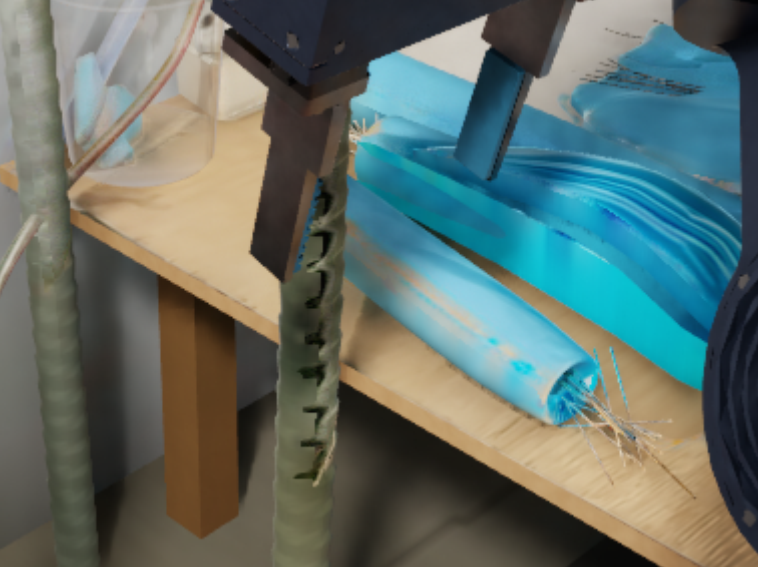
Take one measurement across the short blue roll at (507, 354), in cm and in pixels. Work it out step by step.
Actual span ≈ 3.7 cm
Edges: (483, 386), (539, 312)
Span in the image = sqrt((539 - 483)^2 + (386 - 312)^2) = 93 px
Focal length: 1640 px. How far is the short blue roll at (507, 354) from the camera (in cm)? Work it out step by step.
Distance = focal length * actual span / span in the image = 1640 * 3.7 / 93 = 65.2 cm
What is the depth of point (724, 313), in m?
0.340
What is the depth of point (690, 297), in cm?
65.7
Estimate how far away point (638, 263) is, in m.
0.680
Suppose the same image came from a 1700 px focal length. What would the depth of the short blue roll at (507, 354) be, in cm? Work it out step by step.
Distance = focal length * actual span / span in the image = 1700 * 3.7 / 93 = 67.6 cm
